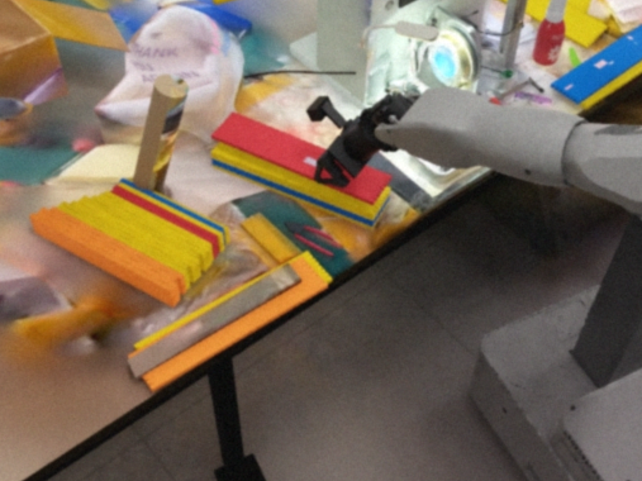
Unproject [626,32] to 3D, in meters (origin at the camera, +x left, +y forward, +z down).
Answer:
(-0.698, 1.908, -0.477)

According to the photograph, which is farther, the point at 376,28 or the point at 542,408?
the point at 542,408

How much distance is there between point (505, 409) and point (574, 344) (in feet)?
0.71

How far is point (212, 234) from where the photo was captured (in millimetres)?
1462

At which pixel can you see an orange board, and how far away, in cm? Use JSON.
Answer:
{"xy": [129, 249], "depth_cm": 143.8}

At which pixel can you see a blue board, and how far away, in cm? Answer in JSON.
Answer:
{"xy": [607, 65], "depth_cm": 181.6}

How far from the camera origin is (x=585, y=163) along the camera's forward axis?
1.09 m

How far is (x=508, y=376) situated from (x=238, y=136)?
83.3 cm

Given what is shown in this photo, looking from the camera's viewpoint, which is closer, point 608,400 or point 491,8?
point 608,400

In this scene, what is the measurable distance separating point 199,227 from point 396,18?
0.56m

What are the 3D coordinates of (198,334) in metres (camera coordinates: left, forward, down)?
(0.195, 1.361, 0.150)

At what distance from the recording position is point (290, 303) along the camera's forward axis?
1410mm

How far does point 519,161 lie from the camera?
1.16 metres

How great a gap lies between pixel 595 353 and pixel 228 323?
90.0 cm

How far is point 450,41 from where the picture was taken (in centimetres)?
157.9

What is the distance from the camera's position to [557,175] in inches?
44.79

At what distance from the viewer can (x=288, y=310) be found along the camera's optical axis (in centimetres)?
140.8

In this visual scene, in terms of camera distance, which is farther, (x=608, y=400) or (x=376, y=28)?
(x=608, y=400)

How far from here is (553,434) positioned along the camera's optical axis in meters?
1.77

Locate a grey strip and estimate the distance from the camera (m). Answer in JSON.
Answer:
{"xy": [167, 348], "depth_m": 1.343}
